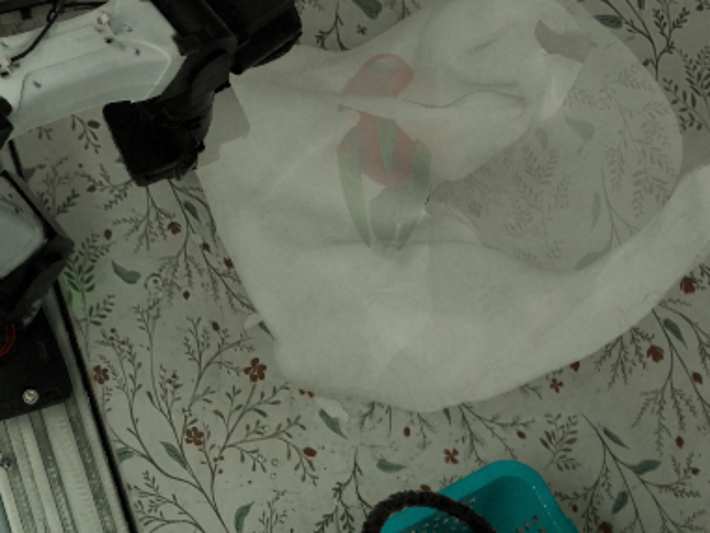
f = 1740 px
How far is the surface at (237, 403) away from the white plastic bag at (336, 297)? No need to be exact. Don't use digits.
fifteen centimetres
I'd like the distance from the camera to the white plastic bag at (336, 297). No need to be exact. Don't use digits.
one hundred thirty-six centimetres
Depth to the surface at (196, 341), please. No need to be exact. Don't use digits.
one hundred forty-six centimetres
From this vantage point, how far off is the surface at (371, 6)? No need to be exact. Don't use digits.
one hundred sixty centimetres
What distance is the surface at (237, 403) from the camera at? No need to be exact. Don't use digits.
one hundred forty-five centimetres
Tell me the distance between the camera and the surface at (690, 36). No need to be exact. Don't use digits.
one hundred sixty-five centimetres
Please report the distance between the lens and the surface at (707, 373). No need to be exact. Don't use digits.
one hundred fifty-three centimetres
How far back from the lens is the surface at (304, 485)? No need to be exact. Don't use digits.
one hundred forty-three centimetres
